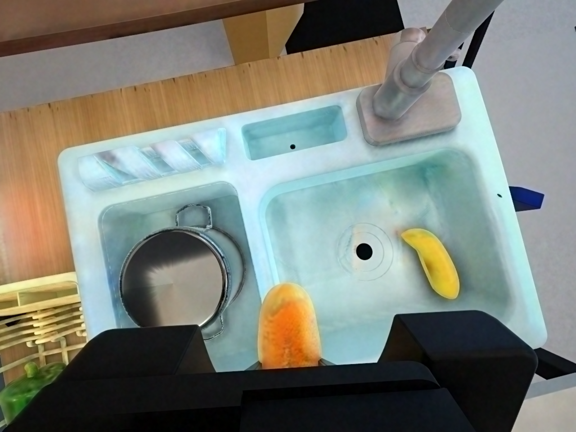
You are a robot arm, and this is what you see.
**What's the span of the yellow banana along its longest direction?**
around 7.7 centimeters

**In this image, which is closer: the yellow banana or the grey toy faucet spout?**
the grey toy faucet spout

